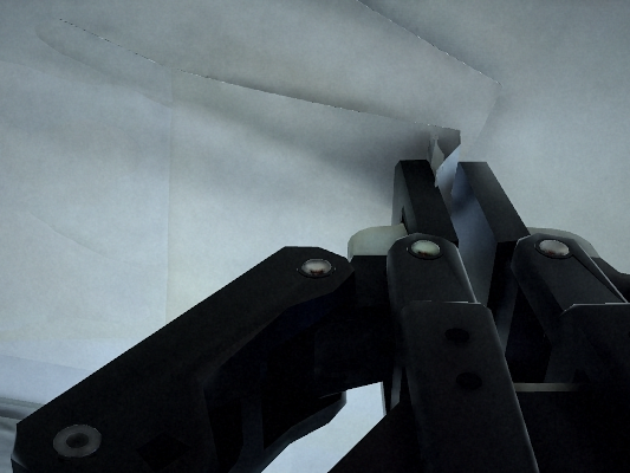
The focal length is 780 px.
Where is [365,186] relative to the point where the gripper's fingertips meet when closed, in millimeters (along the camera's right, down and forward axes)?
(-14, -4, 7)

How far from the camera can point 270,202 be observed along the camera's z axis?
19.2 centimetres

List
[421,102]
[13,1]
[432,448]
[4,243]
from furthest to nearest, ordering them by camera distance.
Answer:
1. [4,243]
2. [421,102]
3. [13,1]
4. [432,448]

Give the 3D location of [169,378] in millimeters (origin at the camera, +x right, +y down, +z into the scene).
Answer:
(-18, 18, 95)

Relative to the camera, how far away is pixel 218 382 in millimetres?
100

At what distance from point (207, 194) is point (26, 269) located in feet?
0.206

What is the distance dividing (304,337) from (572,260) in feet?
0.145

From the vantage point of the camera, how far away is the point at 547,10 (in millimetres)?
164

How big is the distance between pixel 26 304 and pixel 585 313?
176mm

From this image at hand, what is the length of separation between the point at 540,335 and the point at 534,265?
1.4 centimetres

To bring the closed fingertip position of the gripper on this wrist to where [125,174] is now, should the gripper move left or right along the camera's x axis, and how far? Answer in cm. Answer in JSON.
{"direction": "left", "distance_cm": 7.3}

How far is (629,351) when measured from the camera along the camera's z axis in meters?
0.096

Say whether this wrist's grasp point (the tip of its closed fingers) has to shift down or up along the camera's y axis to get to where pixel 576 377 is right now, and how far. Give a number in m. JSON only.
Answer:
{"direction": "down", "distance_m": 0.026}

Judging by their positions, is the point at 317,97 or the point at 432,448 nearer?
the point at 432,448

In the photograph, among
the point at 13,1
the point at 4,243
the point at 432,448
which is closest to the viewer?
the point at 432,448

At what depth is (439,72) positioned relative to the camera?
16.8 centimetres

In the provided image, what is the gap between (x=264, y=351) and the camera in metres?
0.108

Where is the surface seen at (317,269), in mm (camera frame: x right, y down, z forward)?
(0, 5, 119)

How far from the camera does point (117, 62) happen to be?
16.5 cm

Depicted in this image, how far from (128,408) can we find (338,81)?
99mm

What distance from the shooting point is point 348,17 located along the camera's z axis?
0.157 m

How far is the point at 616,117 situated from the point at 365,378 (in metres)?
0.101

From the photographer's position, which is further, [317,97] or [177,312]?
[177,312]

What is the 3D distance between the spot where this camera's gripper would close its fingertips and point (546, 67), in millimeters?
40

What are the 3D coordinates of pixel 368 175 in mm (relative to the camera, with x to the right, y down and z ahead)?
(12, -14, 175)

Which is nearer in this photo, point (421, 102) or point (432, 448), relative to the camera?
point (432, 448)

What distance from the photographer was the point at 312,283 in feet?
0.383
